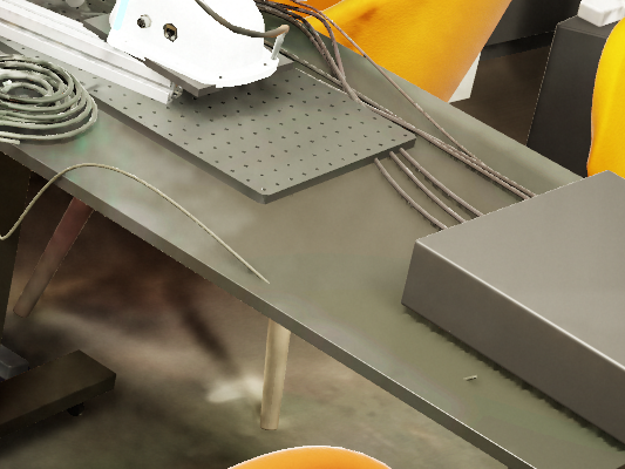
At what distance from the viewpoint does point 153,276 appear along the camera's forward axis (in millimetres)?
4801

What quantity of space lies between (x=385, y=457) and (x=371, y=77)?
797 mm

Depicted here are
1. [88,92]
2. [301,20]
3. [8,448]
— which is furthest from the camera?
[8,448]

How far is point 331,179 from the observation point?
11.793 feet

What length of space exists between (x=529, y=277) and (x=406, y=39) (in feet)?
3.17

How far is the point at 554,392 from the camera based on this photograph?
3224mm

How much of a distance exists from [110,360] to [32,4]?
950 millimetres

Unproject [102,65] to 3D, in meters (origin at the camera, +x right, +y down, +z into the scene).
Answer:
(-0.257, -0.207, 3.675)

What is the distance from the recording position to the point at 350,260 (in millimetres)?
3428

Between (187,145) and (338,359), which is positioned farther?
(187,145)

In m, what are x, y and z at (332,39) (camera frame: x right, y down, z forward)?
(0.026, -0.256, 3.930)

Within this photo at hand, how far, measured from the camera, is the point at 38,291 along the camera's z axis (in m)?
4.59

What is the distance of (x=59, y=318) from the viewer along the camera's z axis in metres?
4.63

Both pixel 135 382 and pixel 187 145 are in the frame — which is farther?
pixel 135 382

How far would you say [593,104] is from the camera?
4.46 meters

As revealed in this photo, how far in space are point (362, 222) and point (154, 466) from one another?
3.018ft

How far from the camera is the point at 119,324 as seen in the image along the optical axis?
15.252ft

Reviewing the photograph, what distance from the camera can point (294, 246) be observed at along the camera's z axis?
11.255 feet

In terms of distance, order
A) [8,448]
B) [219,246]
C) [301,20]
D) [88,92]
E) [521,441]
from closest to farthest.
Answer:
[521,441] < [219,246] < [88,92] < [301,20] < [8,448]

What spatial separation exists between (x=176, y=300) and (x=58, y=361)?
411mm

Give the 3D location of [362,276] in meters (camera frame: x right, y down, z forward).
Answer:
(0.057, 0.047, 3.403)

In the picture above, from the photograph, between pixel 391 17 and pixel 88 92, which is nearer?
pixel 88 92

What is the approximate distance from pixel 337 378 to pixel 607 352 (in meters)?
1.49
